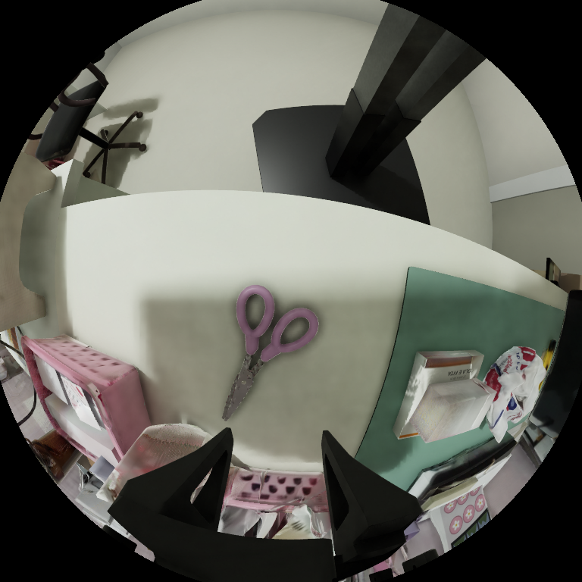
Operator: whether the black office chair at (107, 145) is farther from the viewer than the pink handled scissors at (234, 396)
Return JSON.
Robot: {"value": true}
Operator: which is nearer, the crumpled plastic bag at (501, 376) or the large pink basket at (107, 373)
Return JSON.
Robot: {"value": "large pink basket"}
Operator: Estimate the real-world distance between the pink handled scissors at (234, 396) and the white product box at (421, 373). Answer in cm. Return JSON.
Robot: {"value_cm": 18}
Operator: How far would I have to move to get from the crumpled plastic bag at (501, 376) to the black office chair at (107, 145) in a straight line (cm)? Return JSON.
Robot: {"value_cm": 176}
Operator: Which one is deeper in the image, point (448, 119) or point (292, 362)? Return JSON.
Robot: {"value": "point (448, 119)"}
Operator: Please compute the straight-line distance between point (432, 262) and the large pink basket at (107, 373). Answer in cm. Return JSON.
Robot: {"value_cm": 33}
Operator: how far is it point (465, 310) to point (448, 119)
Answer in cm. Return JSON.
Robot: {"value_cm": 161}
